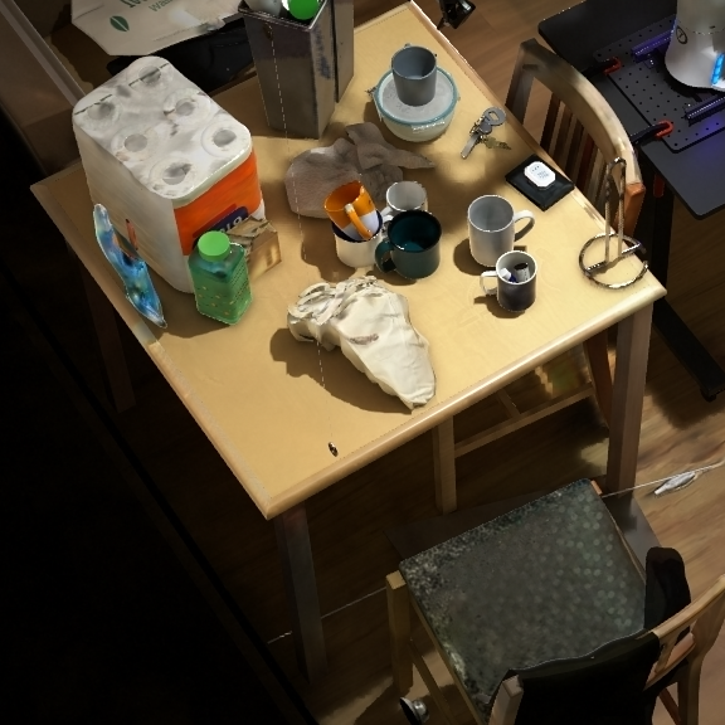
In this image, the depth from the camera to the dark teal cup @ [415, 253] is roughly 424 centimeters.
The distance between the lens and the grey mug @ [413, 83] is 439 centimeters.
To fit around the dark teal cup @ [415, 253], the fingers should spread 10 centimeters.
